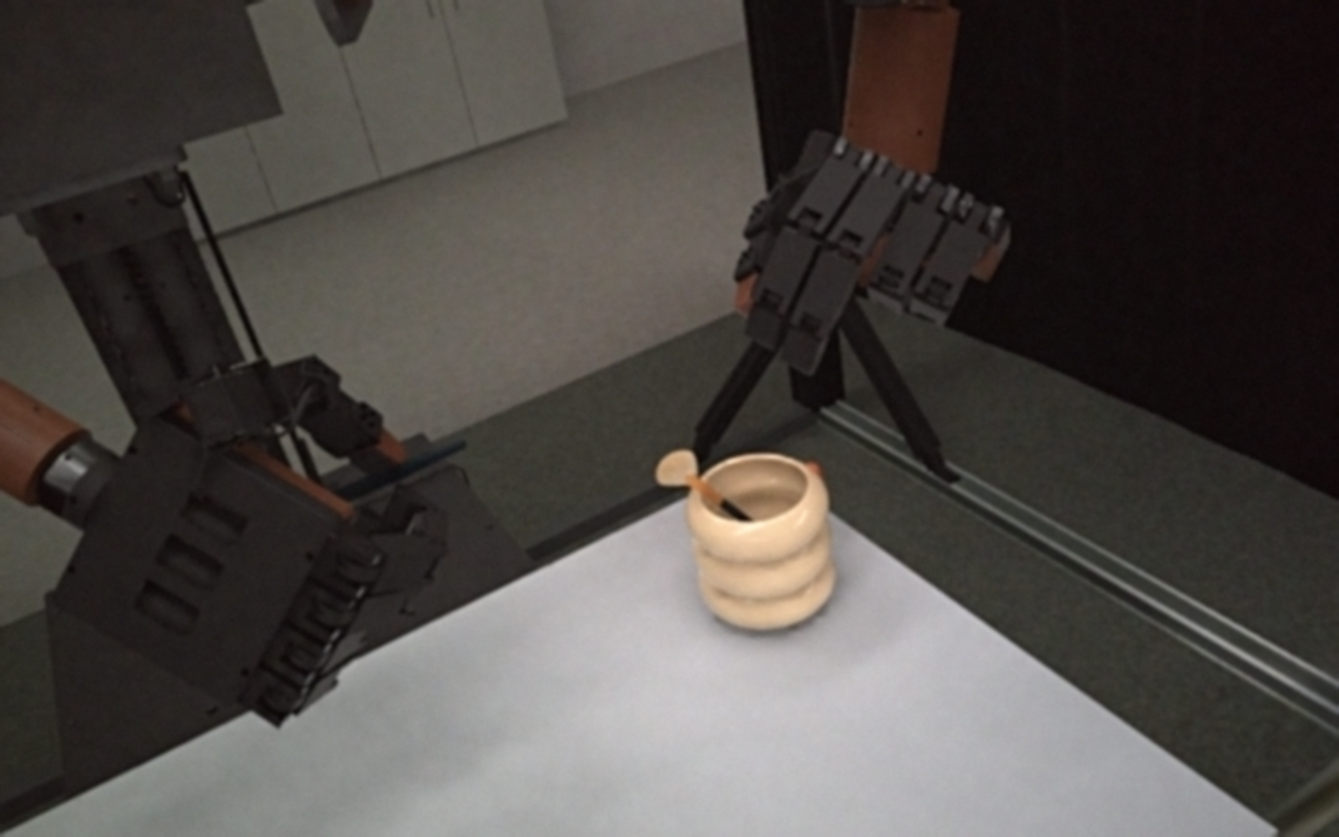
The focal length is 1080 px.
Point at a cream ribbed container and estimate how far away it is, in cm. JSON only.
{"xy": [776, 560], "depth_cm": 76.6}
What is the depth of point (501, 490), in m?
2.18
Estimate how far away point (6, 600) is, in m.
2.17
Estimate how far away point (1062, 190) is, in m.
1.98
